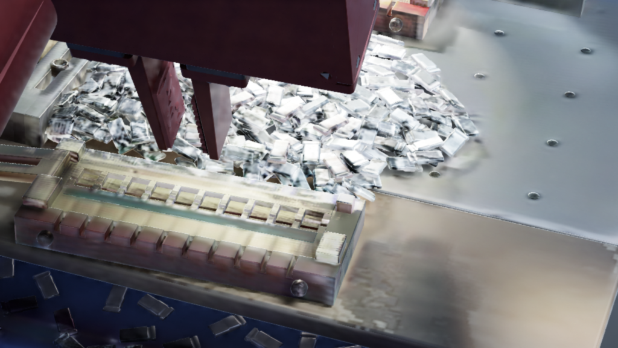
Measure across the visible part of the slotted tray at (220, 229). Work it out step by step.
Physical size ~ 14.9 cm
Edge pixels: (28, 187), (353, 252)
Apparent size = sqrt((353 - 28)**2 + (252 - 187)**2) = 331 px
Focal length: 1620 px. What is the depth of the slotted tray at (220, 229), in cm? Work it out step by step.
Depth = focal length * physical size / apparent size = 1620 * 14.9 / 331 = 72.9 cm
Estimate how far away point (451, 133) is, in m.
0.802
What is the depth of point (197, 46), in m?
0.601
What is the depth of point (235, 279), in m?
0.705
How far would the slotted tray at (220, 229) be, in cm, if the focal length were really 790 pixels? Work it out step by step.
Depth = focal length * physical size / apparent size = 790 * 14.9 / 331 = 35.6 cm
